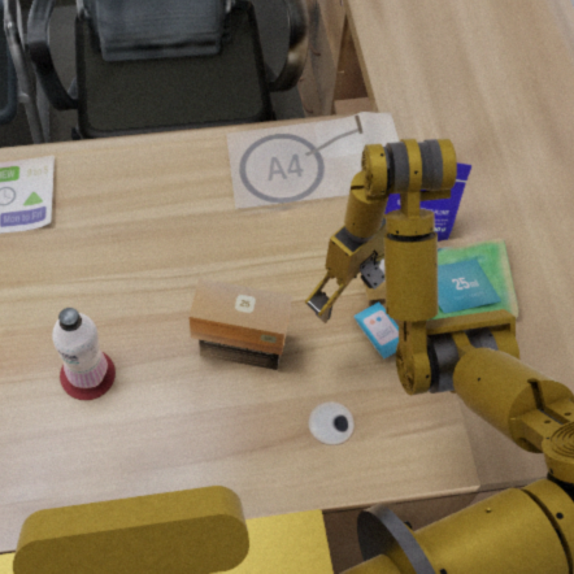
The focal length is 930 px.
the flat rectangular sheet located at column 291, row 149/the drink bottle located at column 90, row 357 farther from lens = flat rectangular sheet
est. length of the long orange box located at column 213, row 304 (feet) = 0.5
depth of the white printed sheet located at column 16, row 201 (feet) = 5.6
